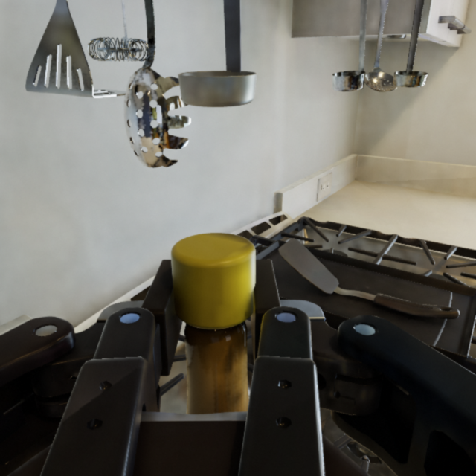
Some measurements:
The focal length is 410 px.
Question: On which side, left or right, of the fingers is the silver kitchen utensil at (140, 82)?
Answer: left

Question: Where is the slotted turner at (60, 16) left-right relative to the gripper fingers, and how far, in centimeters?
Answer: left: 15.1 centimeters

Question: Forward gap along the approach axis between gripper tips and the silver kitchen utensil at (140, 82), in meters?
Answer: 0.231 meters

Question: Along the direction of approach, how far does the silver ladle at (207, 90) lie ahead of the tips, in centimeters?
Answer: 16.0 centimeters

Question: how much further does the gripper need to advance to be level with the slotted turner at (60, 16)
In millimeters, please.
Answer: 278 millimeters

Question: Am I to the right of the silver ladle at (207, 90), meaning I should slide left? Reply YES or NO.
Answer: YES

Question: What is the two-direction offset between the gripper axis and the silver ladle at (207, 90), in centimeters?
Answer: left: 1.3 centimeters and up: 6.6 centimeters

